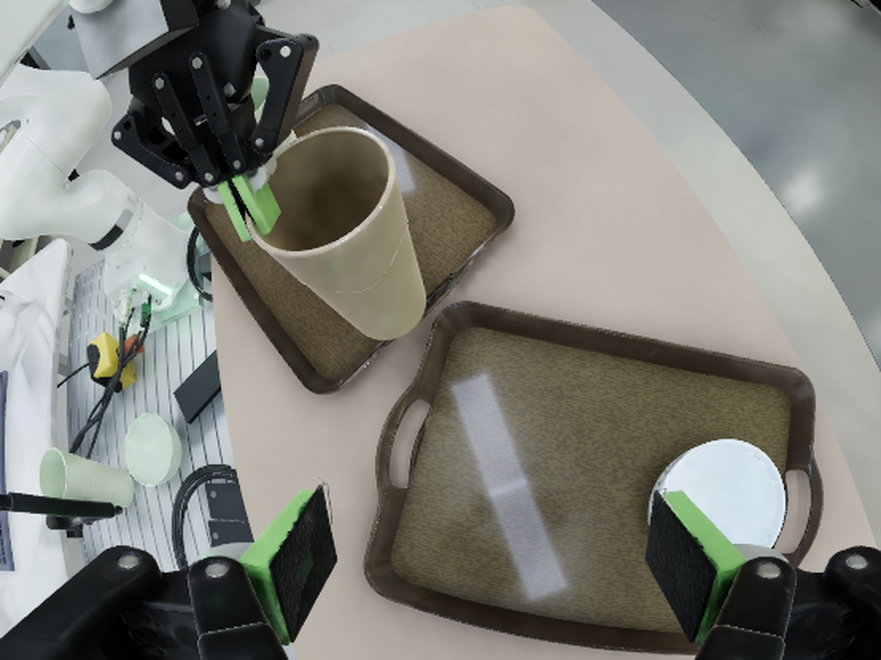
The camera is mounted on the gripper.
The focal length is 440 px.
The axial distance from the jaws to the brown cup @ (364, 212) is 18.7 cm.
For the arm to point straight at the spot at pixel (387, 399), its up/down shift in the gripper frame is 4.2 cm down.
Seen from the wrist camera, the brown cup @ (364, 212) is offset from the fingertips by 9.1 cm left.
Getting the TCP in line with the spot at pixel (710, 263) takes 24.1 cm right and 9.3 cm up.
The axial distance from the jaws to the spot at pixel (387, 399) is 29.1 cm.
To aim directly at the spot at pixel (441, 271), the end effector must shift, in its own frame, up.
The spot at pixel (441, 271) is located 35.6 cm from the end effector's fingertips.
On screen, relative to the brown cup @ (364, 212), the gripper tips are lower.
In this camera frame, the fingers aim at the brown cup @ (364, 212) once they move up.
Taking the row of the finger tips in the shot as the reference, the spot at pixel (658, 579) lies below it.
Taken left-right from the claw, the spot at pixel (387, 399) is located 10.2 cm left.
